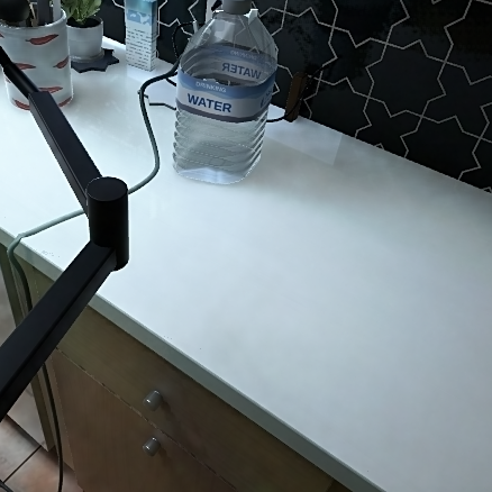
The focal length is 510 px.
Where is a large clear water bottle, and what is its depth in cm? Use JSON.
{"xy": [234, 133], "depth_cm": 83.0}
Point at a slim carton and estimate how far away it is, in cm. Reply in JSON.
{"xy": [146, 38], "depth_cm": 116.1}
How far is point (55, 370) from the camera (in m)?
0.98
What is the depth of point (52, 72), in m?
0.99
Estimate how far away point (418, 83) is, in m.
0.93
